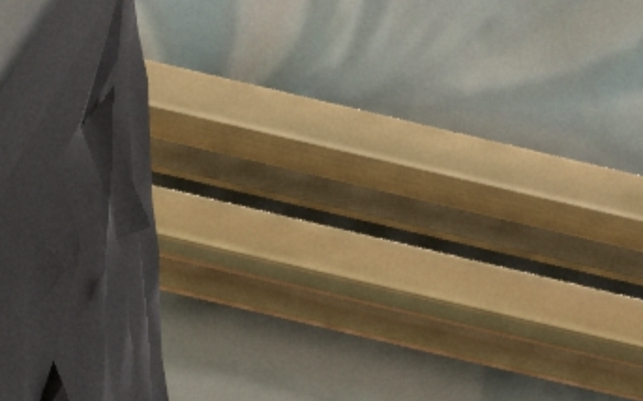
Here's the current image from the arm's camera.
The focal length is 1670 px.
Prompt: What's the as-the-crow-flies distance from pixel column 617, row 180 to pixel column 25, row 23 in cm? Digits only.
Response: 14.2

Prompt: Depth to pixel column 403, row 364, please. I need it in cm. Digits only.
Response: 21.5

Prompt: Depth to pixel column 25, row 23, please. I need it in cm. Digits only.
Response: 6.4

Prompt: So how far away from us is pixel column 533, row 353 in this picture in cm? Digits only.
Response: 20.9

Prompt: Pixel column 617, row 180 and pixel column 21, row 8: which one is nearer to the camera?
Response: pixel column 21, row 8

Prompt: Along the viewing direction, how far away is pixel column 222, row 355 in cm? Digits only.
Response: 21.5

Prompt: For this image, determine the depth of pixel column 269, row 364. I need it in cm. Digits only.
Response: 21.5

